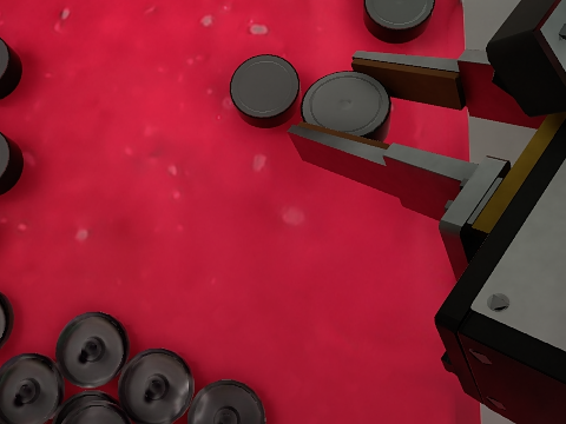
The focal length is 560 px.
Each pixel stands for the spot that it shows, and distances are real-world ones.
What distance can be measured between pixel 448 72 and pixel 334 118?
1.72 inches

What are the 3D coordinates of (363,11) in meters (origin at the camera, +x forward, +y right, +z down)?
(0.285, 0.041, -0.101)

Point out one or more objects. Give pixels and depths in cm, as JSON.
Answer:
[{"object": "black cap", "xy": [265, 86], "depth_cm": 27.5}]

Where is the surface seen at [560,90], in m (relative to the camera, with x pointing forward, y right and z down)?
(0.132, 0.064, -0.028)

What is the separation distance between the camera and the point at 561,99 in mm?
134

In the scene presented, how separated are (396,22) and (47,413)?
24.8 cm

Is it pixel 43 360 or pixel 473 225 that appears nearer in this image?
pixel 473 225

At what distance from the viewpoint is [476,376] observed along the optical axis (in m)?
0.137

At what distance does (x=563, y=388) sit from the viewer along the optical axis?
0.110 meters

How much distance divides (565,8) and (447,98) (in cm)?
7.9

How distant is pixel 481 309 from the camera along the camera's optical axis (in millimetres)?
123

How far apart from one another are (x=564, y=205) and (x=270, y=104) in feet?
0.543

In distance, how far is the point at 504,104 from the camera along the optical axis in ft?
0.633

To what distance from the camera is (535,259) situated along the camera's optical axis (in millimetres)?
125

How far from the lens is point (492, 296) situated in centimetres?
12.4

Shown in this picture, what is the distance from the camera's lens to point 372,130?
209mm

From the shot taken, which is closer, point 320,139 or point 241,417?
point 320,139

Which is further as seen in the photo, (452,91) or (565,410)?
(452,91)
